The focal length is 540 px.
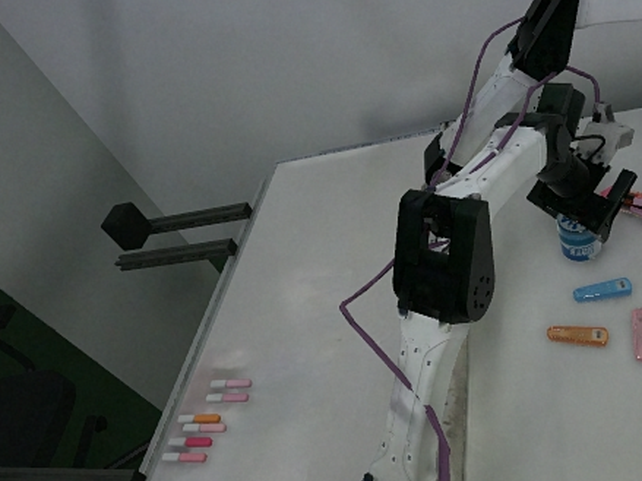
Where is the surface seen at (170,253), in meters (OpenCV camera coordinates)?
(-0.353, 0.031, 1.327)

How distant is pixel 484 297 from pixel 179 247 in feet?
3.042

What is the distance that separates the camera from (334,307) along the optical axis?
1.034 meters

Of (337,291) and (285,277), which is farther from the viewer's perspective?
(285,277)

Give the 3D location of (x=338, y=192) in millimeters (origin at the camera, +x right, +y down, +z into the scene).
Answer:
(43, -113, 1276)

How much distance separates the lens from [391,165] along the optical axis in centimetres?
126.3

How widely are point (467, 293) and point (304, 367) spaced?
1.667ft

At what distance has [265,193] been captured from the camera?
4.616 ft

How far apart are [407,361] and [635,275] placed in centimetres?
48.6

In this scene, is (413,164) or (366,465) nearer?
(366,465)

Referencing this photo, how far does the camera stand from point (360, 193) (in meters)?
1.239

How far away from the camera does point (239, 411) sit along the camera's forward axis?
961mm

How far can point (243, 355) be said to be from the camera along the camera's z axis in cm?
104.6

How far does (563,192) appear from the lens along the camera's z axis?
0.763 m

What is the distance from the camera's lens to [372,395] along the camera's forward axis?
0.870 m

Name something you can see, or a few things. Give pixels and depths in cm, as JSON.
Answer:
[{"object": "translucent orange case", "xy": [582, 334], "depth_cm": 77.7}, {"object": "translucent blue case", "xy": [593, 293], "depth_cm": 81.4}, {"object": "blue round jar", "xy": [573, 246], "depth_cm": 85.2}]

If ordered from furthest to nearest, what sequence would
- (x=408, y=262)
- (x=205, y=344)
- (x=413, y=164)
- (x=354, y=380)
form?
(x=413, y=164), (x=205, y=344), (x=354, y=380), (x=408, y=262)

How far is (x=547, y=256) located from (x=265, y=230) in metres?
0.647
